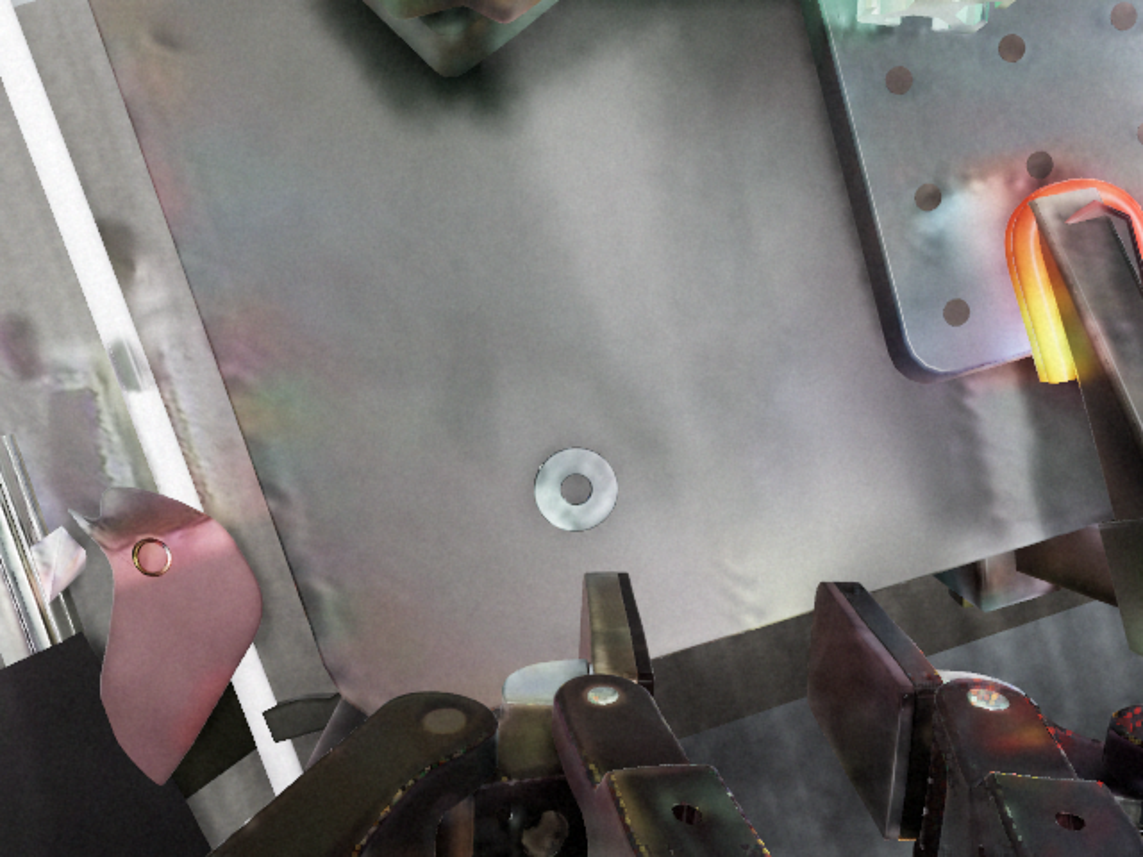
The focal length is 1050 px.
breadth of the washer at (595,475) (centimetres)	1.9
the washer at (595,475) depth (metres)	0.235
